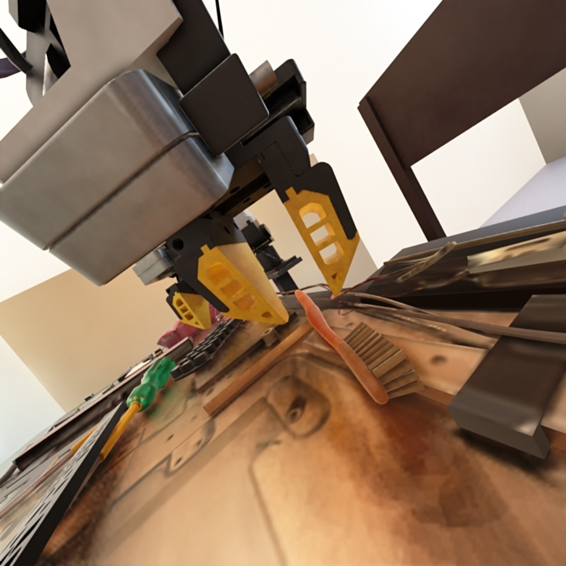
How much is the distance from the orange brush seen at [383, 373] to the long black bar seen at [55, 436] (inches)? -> Approx. 17.8 in
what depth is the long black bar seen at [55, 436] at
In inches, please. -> Approx. 12.2 in
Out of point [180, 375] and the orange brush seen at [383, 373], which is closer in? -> The orange brush seen at [383, 373]
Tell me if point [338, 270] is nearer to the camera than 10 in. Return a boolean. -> True
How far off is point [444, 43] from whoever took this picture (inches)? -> Approx. 18.2 in
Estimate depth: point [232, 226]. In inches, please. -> Approx. 6.2 in
